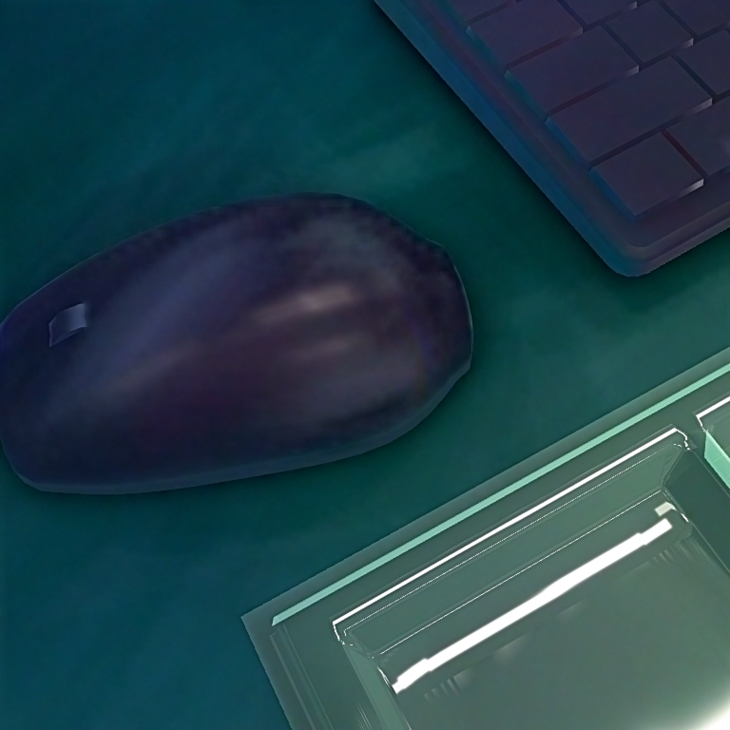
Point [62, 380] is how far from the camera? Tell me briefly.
173 mm.
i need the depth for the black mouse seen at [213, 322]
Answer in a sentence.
Its depth is about 164 mm.
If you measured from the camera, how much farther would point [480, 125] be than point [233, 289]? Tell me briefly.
69 mm, approximately.
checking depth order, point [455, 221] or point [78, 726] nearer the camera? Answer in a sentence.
Point [78, 726] sits closer.
